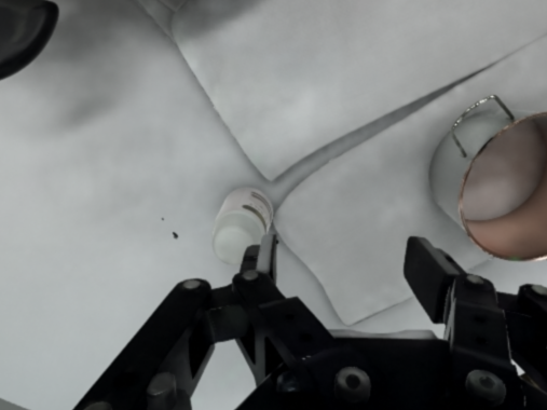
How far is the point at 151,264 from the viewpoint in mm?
319

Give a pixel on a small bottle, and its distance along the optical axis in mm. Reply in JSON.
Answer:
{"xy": [249, 205], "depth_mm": 255}

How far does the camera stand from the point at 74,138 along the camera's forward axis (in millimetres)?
289

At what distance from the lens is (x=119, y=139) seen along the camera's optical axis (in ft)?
0.94

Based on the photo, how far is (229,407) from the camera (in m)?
0.37

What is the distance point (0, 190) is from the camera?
0.31 metres

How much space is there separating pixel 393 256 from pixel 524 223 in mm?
99

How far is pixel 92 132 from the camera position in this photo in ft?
0.94

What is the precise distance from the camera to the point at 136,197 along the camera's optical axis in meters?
0.30

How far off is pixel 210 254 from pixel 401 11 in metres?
0.24

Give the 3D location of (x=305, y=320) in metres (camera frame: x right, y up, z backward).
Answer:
(0.009, -0.030, -0.086)

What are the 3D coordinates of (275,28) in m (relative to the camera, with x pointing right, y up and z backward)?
(0.003, 0.119, -0.245)

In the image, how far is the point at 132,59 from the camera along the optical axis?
0.27 m

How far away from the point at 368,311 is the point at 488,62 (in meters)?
0.22
